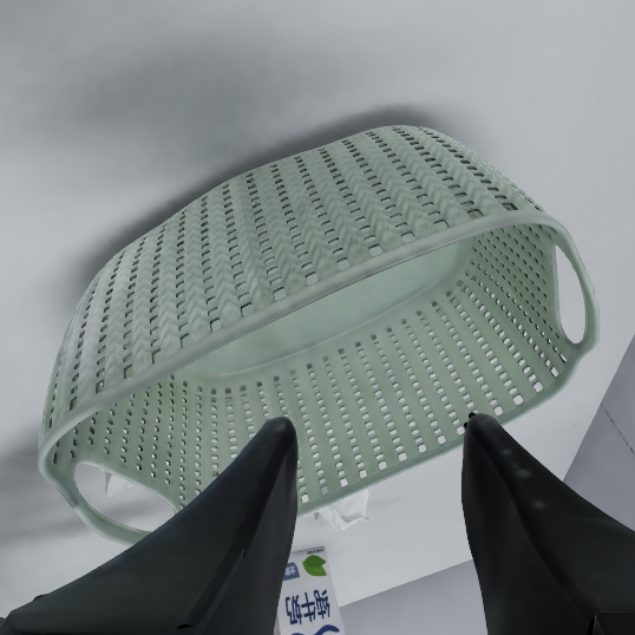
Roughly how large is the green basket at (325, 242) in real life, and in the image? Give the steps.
True size: about 19.8 cm
Edge pixels: (39, 446), (558, 221)
Apparent size = sqrt((558 - 39)^2 + (446 - 221)^2) = 566 px
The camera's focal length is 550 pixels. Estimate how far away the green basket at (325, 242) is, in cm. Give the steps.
Depth = focal length * true size / apparent size = 550 * 19.8 / 566 = 19.2 cm
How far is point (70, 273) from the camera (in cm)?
25.4
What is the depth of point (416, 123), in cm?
25.2
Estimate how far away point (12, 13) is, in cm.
17.7
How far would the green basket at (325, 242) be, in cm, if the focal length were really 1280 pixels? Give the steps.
Depth = focal length * true size / apparent size = 1280 * 19.8 / 566 = 44.8 cm
